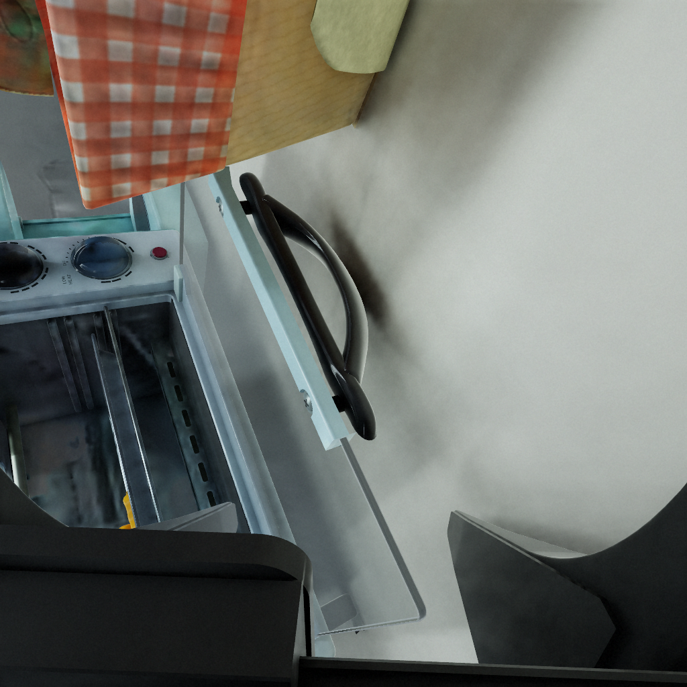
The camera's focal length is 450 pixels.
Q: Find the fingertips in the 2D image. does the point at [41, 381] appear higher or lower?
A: In the 2D image, the point at [41, 381] appears higher than the fingertips.
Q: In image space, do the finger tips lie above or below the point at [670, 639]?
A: In the image, the finger tips are above the point at [670, 639].
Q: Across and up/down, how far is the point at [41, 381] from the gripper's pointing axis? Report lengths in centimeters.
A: It's 24.7 cm to the left and 7.5 cm down.
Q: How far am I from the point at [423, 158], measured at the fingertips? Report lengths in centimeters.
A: Around 12.6 cm, I'd say.
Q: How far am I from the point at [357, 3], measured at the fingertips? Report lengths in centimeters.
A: Around 16.1 cm, I'd say.
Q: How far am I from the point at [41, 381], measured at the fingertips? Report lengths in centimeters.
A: Around 31.8 cm, I'd say.
